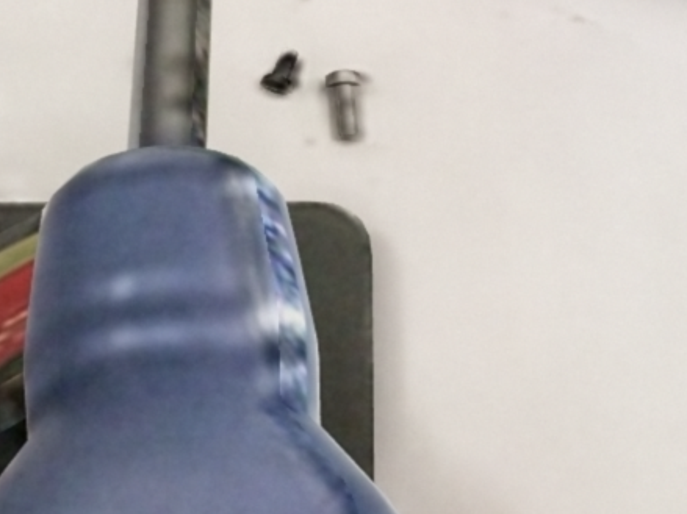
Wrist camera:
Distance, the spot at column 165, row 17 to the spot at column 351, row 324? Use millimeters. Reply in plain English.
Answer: The actual distance between the spot at column 165, row 17 and the spot at column 351, row 324 is close to 92mm.
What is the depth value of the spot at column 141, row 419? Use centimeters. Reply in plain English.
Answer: Looking through the camera, the spot at column 141, row 419 is about 10.4cm away.
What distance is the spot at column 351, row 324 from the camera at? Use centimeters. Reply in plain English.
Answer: The camera sees the spot at column 351, row 324 at a depth of 21.7cm.
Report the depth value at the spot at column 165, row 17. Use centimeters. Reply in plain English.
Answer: The spot at column 165, row 17 is at a depth of 13.2cm.
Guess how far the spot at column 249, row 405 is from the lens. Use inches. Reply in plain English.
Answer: The distance from the camera to the spot at column 249, row 405 is 4.2in.
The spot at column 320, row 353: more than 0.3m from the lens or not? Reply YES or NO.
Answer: NO
